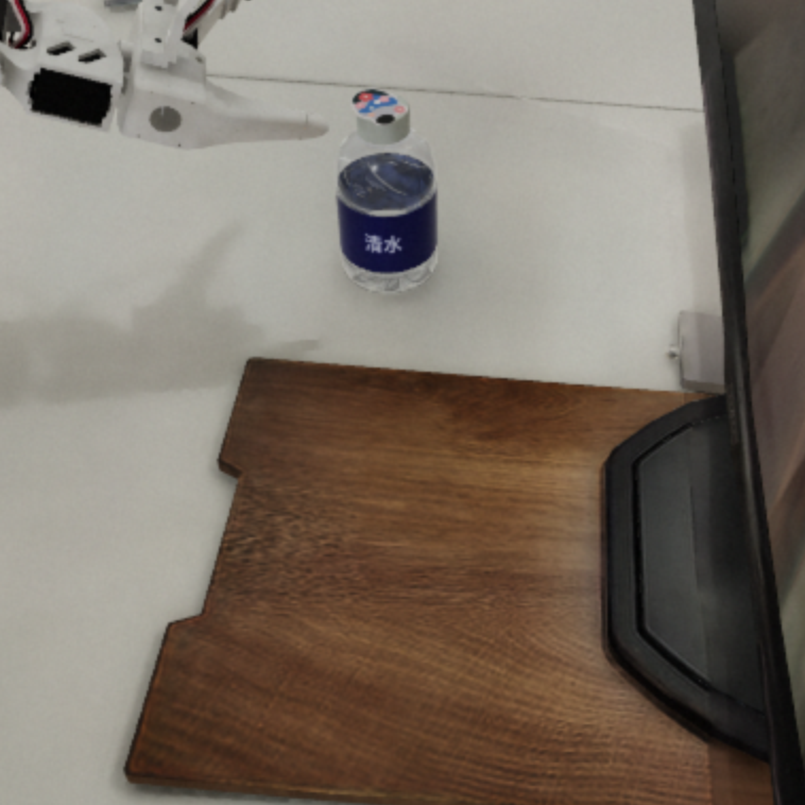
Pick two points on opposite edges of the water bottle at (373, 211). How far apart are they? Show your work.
Real size ≈ 5.7 cm
Opposite edges: (338, 213), (437, 210)
Size in the image = sqrt((437 - 338)^2 + (213 - 210)^2) = 99 px
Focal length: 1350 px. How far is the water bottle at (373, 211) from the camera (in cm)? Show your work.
Distance from the camera = focal length * real size / size in the image = 1350 * 5.7 / 99 = 77.7 cm
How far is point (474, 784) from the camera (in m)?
0.588
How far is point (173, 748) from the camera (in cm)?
59.8
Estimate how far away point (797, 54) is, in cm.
60.8
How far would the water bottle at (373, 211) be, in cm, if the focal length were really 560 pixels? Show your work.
Distance from the camera = focal length * real size / size in the image = 560 * 5.7 / 99 = 32.2 cm
